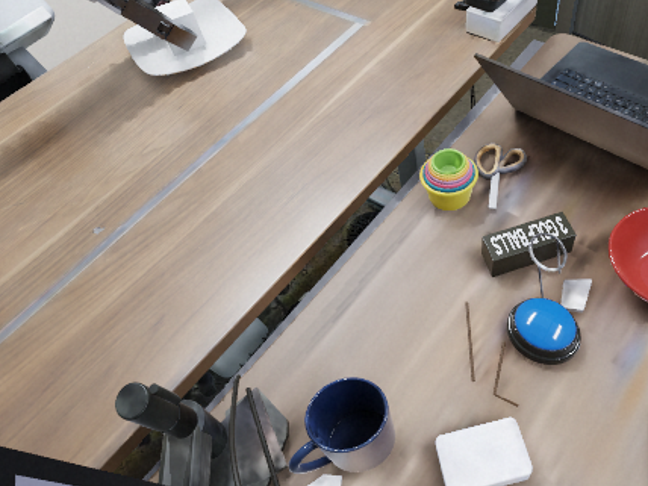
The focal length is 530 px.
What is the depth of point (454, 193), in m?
0.776
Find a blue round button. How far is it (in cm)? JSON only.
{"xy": [539, 330], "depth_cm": 65.6}
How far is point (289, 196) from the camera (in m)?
0.803
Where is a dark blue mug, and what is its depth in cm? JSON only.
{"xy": [350, 439], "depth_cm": 63.3}
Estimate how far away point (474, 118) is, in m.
0.937
